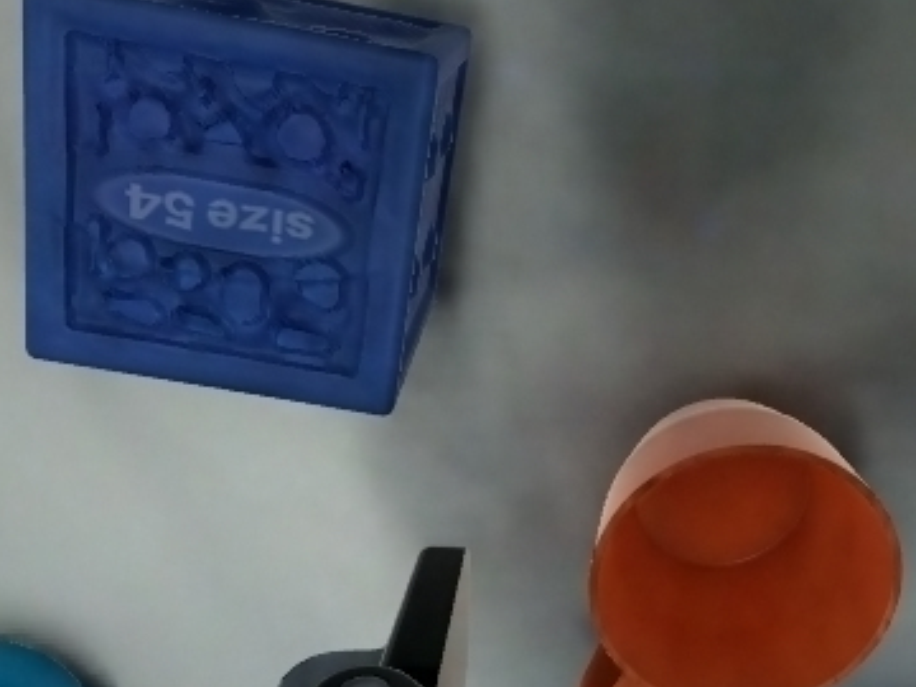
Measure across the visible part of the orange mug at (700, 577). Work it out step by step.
Actual span ≈ 5.5 cm
Endpoints: (590, 566), (897, 597)
Apparent span = √((897 - 590)² + (597 - 566)²) = 309 px
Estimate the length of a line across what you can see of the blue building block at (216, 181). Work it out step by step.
Actual span ≈ 6.5 cm
Endpoints: (23, 150), (444, 219)
Apparent span = √((444 - 23)² + (219 - 150)²) = 427 px
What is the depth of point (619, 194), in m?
0.197
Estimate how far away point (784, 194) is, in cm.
19.8
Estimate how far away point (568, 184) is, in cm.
19.6
